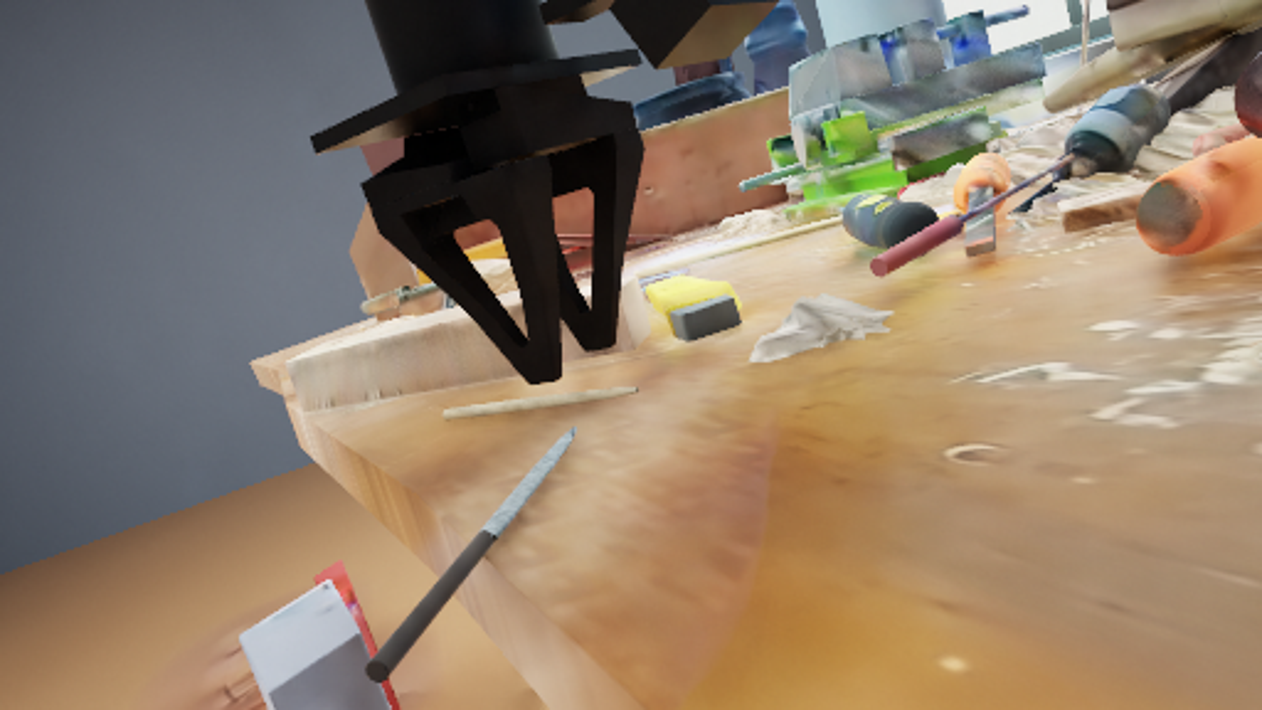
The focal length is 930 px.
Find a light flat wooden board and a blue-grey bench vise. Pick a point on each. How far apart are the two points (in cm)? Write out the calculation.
Light flat wooden board: pixel (442, 346), depth ≈ 45.4 cm
Blue-grey bench vise: pixel (898, 124), depth ≈ 70.8 cm
Gap in the image plane ≈ 34.3 cm
Depth gap = 70.8 − 45.4 = 25.4 cm
Straight-line distance = √(gap in the image plane² + depth gap²) = √(34.3² + 25.4²) = 42.7 cm
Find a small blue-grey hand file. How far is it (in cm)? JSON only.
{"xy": [437, 600], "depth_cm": 18.3}
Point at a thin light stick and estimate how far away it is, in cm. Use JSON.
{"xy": [516, 408], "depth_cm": 35.1}
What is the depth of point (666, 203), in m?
0.963
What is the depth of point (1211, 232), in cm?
26.2
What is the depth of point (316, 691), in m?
1.032
